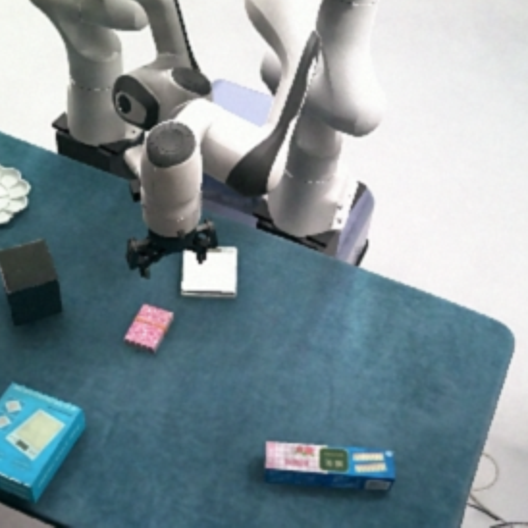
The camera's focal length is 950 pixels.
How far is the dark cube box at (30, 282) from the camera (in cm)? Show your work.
Physical size ~ 13.6 cm
Opposite edges: (20, 245), (40, 317)
Apparent size = sqrt((40 - 20)**2 + (317 - 245)**2) = 75 px
Depth = focal length * physical size / apparent size = 950 * 13.6 / 75 = 172.3 cm
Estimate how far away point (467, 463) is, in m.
1.63
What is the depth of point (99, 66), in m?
1.91
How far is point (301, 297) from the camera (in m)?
1.83
